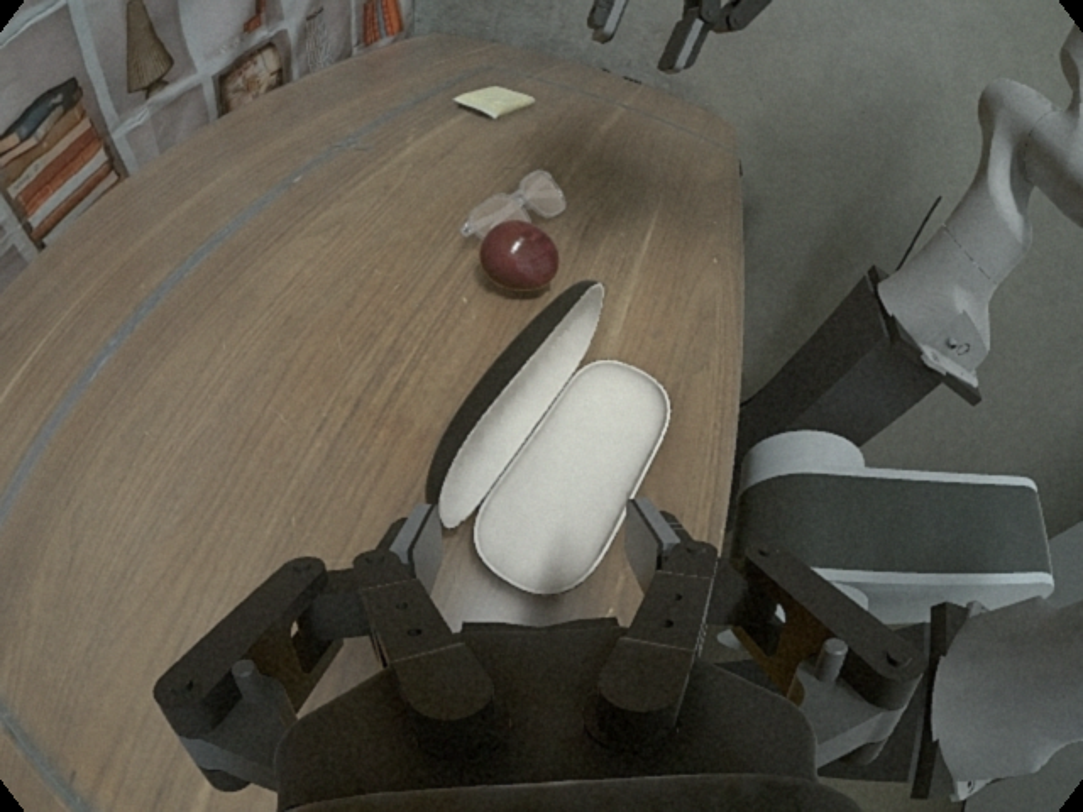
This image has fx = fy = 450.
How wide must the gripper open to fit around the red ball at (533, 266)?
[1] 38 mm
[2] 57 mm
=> [2]
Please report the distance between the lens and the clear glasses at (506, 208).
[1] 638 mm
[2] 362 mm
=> [2]
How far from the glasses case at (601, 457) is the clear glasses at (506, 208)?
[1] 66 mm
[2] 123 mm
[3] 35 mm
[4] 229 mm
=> [4]
